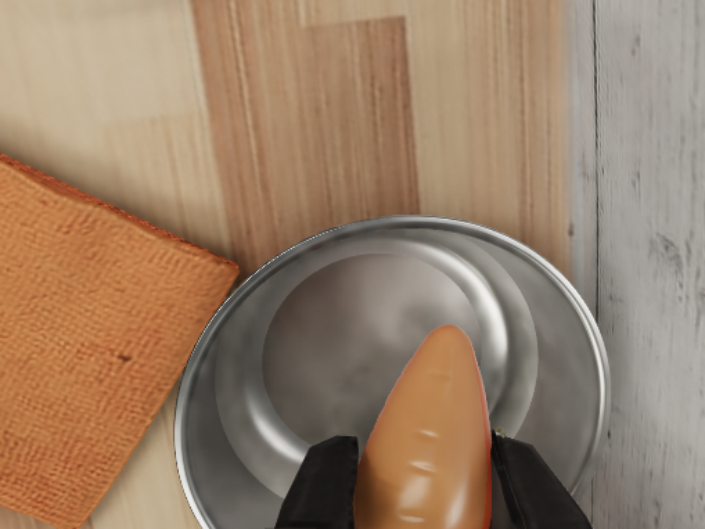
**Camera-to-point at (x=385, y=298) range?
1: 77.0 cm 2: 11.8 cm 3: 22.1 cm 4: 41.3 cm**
3

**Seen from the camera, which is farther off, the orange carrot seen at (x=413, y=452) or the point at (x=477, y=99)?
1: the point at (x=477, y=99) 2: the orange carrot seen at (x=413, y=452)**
1

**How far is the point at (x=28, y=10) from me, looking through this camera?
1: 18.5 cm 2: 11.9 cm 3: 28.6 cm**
1

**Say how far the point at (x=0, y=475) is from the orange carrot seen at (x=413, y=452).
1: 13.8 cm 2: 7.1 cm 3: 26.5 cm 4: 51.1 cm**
1

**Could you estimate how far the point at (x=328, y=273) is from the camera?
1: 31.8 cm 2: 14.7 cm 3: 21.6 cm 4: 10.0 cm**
3

